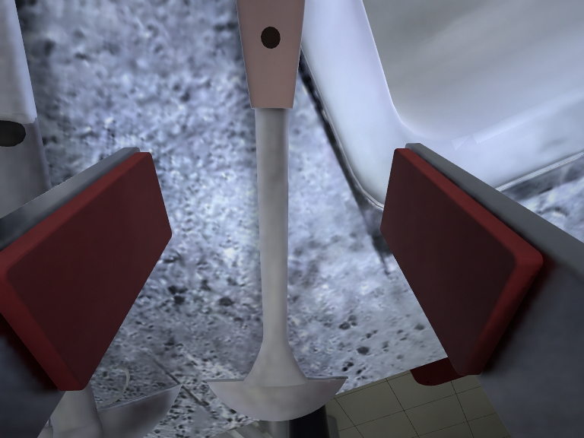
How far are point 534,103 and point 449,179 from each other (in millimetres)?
149

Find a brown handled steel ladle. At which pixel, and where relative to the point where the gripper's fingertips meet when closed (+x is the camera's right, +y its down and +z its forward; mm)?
(279, 398), offset (-2, 99, 76)

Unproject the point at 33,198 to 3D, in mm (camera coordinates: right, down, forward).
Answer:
(-101, -8, 113)

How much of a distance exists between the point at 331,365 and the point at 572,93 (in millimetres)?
218

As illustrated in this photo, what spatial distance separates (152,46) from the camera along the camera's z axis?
0.123 metres

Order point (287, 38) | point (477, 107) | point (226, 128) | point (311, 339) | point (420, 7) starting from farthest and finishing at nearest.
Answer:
1. point (420, 7)
2. point (311, 339)
3. point (477, 107)
4. point (226, 128)
5. point (287, 38)

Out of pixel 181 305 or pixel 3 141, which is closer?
pixel 3 141

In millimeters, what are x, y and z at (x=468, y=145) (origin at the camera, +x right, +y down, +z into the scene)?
(91, -38, 149)

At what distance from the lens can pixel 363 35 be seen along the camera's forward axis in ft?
0.408

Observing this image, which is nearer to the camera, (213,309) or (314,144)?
(314,144)

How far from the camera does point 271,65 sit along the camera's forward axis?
4.12 inches

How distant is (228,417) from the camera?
243mm

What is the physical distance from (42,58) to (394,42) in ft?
0.926

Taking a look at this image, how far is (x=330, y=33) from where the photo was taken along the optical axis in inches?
4.81

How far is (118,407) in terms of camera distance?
14.8cm

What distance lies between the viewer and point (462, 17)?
0.276 meters

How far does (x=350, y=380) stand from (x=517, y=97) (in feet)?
0.723

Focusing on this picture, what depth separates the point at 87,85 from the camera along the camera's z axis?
5.08 inches
